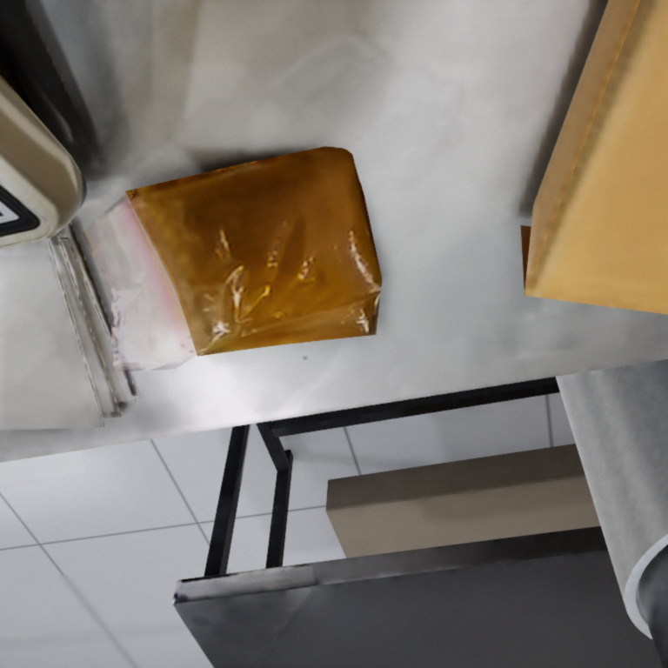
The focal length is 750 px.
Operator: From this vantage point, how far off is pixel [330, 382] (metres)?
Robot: Approximately 0.334 metres
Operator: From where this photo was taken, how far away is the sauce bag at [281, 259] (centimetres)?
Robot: Approximately 27.5 centimetres
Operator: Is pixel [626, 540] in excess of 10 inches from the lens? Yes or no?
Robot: Yes
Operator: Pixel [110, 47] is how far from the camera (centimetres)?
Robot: Approximately 24.7 centimetres
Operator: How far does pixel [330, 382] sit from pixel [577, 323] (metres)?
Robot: Approximately 0.107 metres
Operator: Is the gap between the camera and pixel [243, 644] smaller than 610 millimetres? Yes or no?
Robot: No
